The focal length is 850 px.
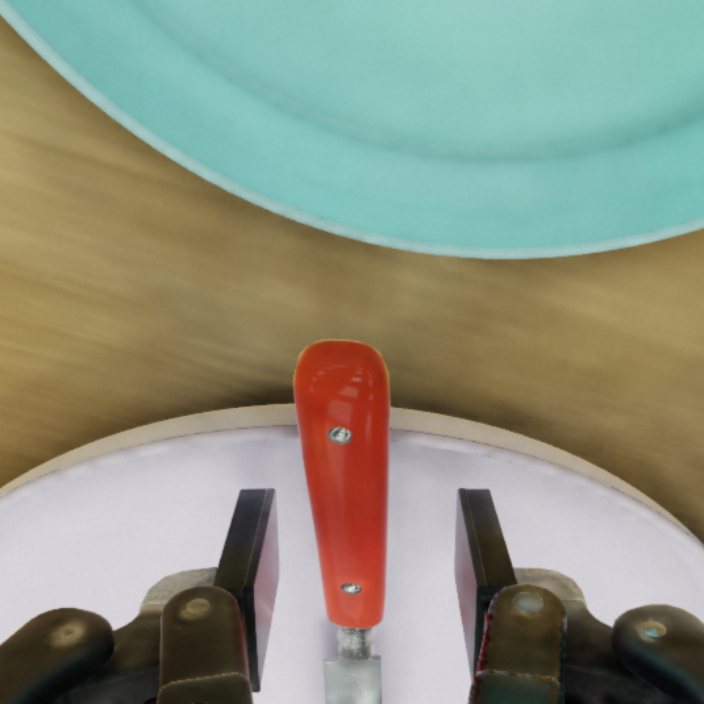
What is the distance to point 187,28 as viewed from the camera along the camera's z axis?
5.63 inches

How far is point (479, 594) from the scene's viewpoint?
5.50 inches

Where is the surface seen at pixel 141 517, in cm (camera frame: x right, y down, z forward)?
(-5.2, 4.1, 21.0)

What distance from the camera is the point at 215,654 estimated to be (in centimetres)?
12.2

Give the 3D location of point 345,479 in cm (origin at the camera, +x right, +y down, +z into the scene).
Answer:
(-0.1, 2.4, 16.0)

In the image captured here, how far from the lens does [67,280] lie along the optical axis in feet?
0.573

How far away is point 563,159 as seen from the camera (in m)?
0.153

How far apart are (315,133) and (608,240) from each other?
5.4cm

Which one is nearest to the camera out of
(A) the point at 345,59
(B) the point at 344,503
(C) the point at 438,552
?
(A) the point at 345,59

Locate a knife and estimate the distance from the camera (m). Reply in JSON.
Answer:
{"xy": [332, 432], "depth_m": 0.151}

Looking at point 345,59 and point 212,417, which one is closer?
point 345,59

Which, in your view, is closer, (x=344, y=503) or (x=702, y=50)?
(x=702, y=50)

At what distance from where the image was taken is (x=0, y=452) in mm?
202

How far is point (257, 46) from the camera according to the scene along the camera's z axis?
0.144 metres

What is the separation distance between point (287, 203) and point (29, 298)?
0.226ft

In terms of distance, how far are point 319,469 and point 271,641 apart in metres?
0.100

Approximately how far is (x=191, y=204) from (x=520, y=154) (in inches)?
2.46

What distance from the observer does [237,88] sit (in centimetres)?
14.7
